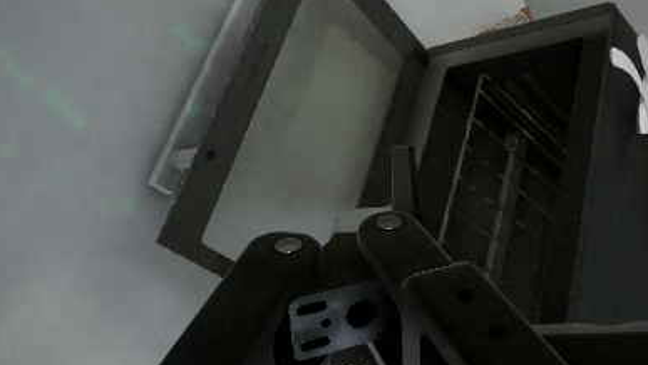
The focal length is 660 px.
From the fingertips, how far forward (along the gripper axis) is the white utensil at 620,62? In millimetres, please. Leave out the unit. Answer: 268
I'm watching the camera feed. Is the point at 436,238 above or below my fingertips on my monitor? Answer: below
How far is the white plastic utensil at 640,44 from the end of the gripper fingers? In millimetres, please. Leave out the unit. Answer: 335
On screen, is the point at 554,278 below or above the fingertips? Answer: below
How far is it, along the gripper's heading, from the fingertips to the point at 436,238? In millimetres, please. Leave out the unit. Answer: 331
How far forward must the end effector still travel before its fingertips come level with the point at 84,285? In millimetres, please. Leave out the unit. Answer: 176
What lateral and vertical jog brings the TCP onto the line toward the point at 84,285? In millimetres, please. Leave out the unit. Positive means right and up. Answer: [-216, -161]
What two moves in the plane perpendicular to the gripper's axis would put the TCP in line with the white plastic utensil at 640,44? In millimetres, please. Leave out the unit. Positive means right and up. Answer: [+146, -48]
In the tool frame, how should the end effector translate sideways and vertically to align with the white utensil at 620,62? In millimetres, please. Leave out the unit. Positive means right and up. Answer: [+122, -52]
